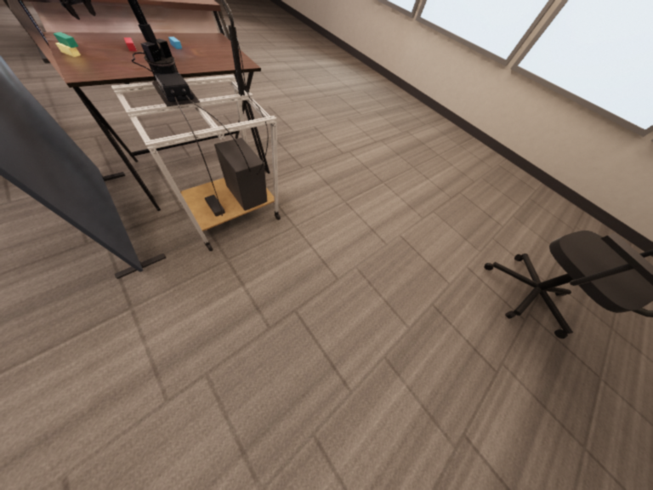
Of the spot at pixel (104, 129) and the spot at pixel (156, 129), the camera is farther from the spot at pixel (156, 129).
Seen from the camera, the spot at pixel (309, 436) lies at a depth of 92 cm.
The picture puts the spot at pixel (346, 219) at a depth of 162 cm.
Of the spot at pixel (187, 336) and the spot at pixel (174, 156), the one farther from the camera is the spot at pixel (174, 156).
